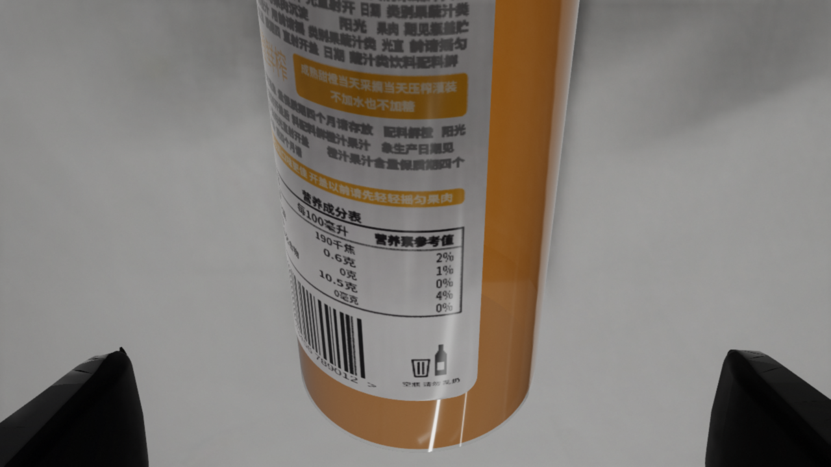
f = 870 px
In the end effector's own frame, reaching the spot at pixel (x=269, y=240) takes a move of 1.5 inches to the left, 0.7 inches down and 3.6 inches forward.
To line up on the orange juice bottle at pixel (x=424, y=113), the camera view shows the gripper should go up.
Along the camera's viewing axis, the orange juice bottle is 5.0 inches out.
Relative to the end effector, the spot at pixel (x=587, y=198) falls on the right.
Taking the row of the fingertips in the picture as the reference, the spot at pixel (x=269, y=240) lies above it.
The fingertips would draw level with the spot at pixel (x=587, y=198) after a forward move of 3.2 inches.
